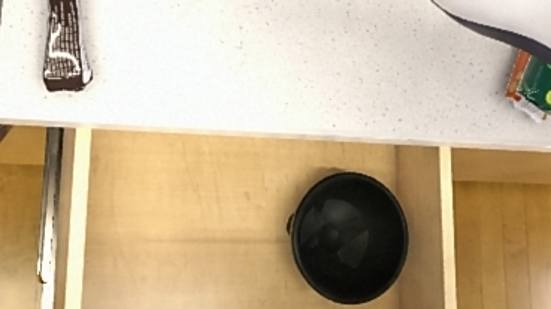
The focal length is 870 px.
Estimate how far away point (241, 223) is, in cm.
85.5
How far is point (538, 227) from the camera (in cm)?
181.8
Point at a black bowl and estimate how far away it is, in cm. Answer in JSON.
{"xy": [329, 238], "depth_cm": 87.9}
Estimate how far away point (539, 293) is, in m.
1.785
